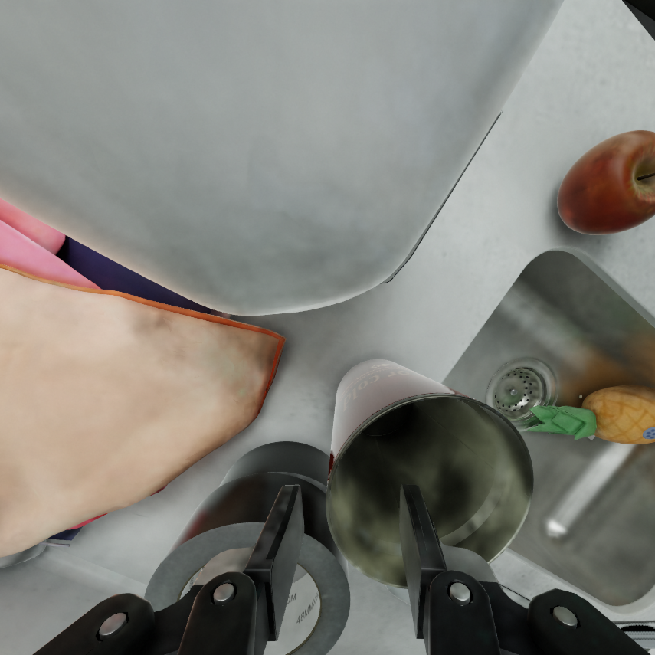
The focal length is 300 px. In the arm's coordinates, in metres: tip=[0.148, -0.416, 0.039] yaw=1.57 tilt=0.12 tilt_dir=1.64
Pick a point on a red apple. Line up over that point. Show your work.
Red apple: pixel (631, 172)
Where the gripper would land: (340, 418)
Offset right in the image ≈ 0.193 m
Offset up in the image ≈ 0.158 m
Image right, in the arm's axes = (cos(yaw), sin(yaw)) = (cos(1.57), sin(1.57)) = (0.001, 1.000)
Image up, in the arm's axes = (-sin(yaw), cos(yaw)) = (-1.000, 0.001)
Move = offset right * image right + offset up * image up = 0.193 * (0.001, 1.000) + 0.158 * (-1.000, 0.001) = (-0.158, 0.193) m
Target = tip + move = (0.148, -0.416) + (-0.158, 0.193) = (-0.010, -0.223) m
Length of the move = sqrt((-0.158)^2 + 0.193^2) = 0.249 m
Lined up already (within 0.02 m)? 0.249 >= 0.02, so no
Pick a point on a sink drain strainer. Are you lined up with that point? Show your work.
Sink drain strainer: pixel (512, 393)
Where the gripper would land: (340, 418)
Offset right in the image ≈ 0.277 m
Offset up in the image ≈ -0.057 m (measured parallel to the ground, though from here the point appears above the landing spot)
Image right, in the arm's axes = (cos(yaw), sin(yaw)) = (cos(1.57), sin(1.57)) = (0.001, 1.000)
Image up, in the arm's axes = (-sin(yaw), cos(yaw)) = (-1.000, 0.001)
Move = offset right * image right + offset up * image up = 0.277 * (0.001, 1.000) + (-0.057) * (-1.000, 0.001) = (0.057, 0.277) m
Target = tip + move = (0.148, -0.416) + (0.057, 0.277) = (0.205, -0.139) m
Length of the move = sqrt(0.057^2 + 0.277^2) = 0.283 m
Lined up (within 0.02 m)? 0.283 >= 0.02, so no
